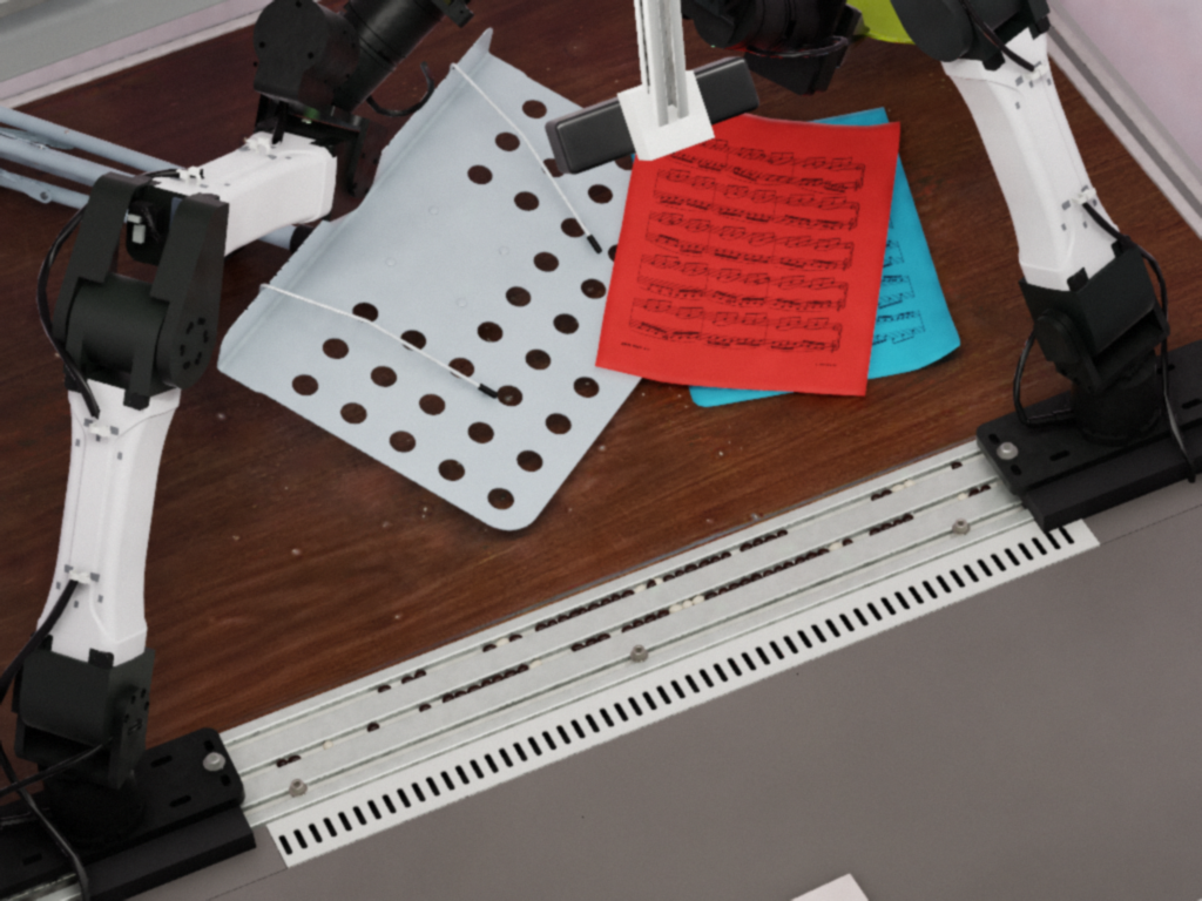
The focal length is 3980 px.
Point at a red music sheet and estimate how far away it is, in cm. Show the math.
Location: (780, 245)
Edges: (621, 230), (882, 265)
Size in the image = √((882 - 621)² + (265 - 230)²) = 263 px
Actual size ≈ 20.7 cm
Distance from the camera = focal length × actual size / size in the image = 3980 × 20.7 / 263 = 313.3 cm
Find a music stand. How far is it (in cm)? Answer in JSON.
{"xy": [473, 249], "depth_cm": 309.1}
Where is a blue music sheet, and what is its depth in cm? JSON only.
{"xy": [898, 327], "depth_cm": 307.2}
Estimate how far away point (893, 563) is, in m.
2.913
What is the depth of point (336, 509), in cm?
299.6
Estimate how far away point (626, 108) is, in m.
2.263
